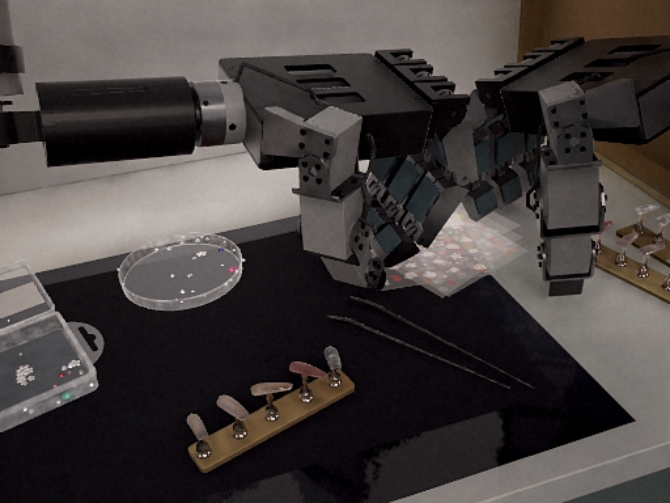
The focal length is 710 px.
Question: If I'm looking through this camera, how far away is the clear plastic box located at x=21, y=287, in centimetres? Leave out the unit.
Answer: 57.2

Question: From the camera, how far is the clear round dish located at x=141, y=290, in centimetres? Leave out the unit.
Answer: 57.6

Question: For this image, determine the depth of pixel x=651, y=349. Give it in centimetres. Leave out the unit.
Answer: 49.5

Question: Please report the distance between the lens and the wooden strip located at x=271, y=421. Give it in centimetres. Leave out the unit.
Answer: 44.5

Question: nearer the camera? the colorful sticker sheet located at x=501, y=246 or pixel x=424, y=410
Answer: pixel x=424, y=410

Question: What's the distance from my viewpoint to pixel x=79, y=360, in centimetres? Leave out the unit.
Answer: 50.1

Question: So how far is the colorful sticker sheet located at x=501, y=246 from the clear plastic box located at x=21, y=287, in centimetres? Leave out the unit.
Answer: 39.9

